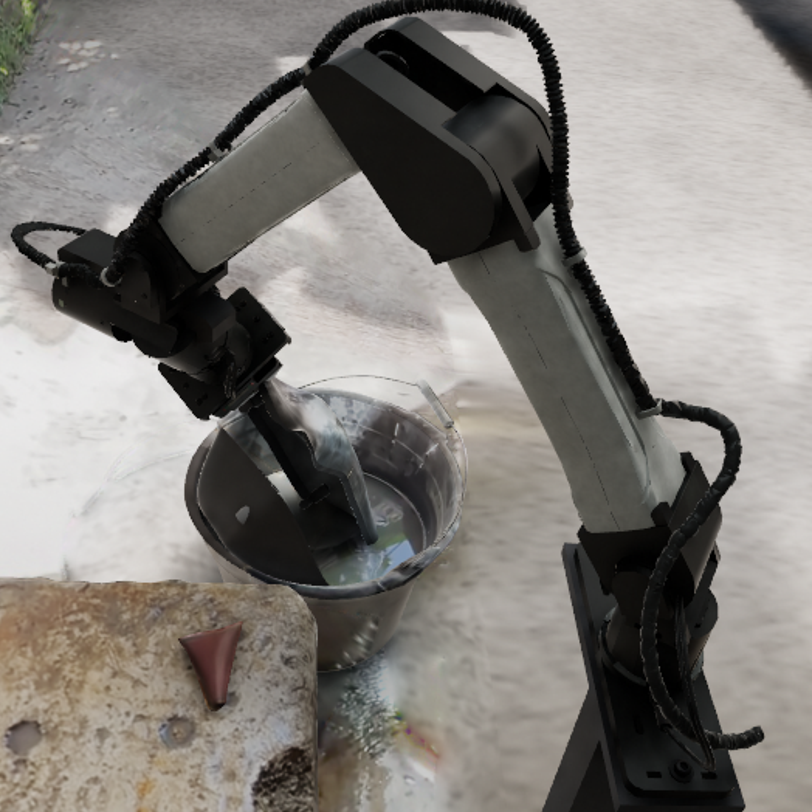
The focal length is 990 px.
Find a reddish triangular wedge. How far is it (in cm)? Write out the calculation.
Location: (209, 671)
Endpoints: (210, 630), (227, 694)
Apparent span = sqrt((227 - 210)^2 + (694 - 630)^2) = 66 px
Physical span: about 4.7 cm
Depth = focal length * physical span / apparent span = 990 * 4.7 / 66 = 70.5 cm
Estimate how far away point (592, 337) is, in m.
0.558
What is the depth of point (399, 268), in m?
1.752
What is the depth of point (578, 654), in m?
1.162
